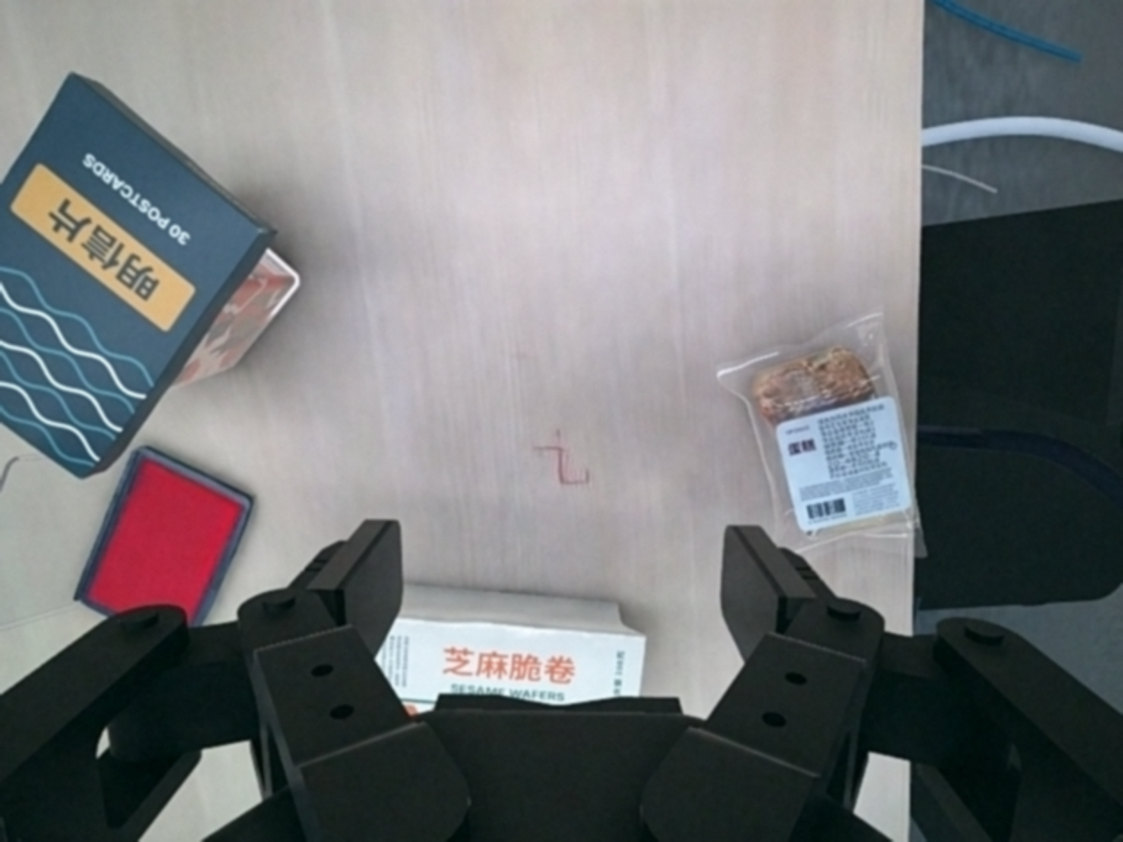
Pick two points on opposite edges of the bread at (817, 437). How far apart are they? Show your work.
Physical size ≈ 13.4 cm
Edge pixels: (800, 343), (837, 549)
Size in the image = sqrt((837 - 800)^2 + (549 - 343)^2) = 209 px
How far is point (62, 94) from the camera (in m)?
0.269
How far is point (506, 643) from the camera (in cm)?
40.5
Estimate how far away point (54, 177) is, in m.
0.276
